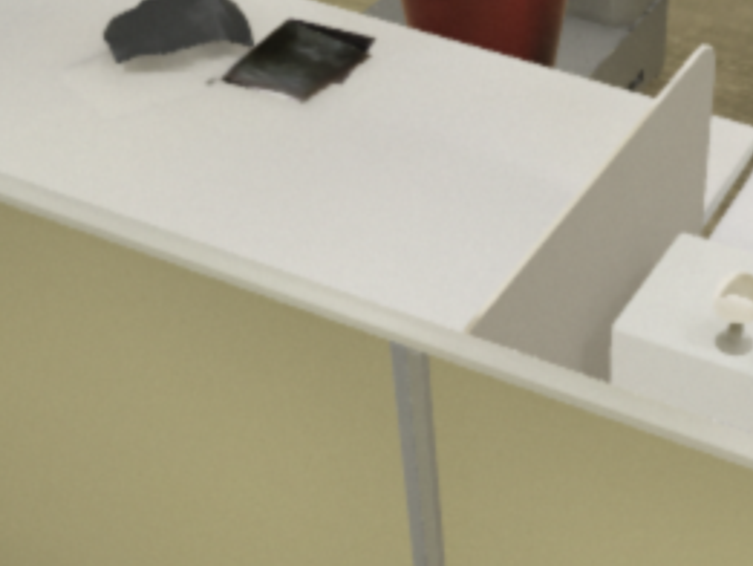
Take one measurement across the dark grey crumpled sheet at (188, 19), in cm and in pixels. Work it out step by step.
Actual span ≈ 18.3 cm
Opposite edges: (104, 30), (242, 12)
Apparent span = √((242 − 104)² + (30 − 12)²) = 139 px
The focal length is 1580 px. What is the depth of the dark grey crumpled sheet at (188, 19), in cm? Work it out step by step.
Depth = focal length × actual span ÷ apparent span = 1580 × 18.3 ÷ 139 = 208.0 cm
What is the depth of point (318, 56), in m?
2.12
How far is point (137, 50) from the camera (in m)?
2.08
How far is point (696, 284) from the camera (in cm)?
157.2
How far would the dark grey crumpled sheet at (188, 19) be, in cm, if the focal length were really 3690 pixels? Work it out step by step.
Depth = focal length × actual span ÷ apparent span = 3690 × 18.3 ÷ 139 = 485.8 cm
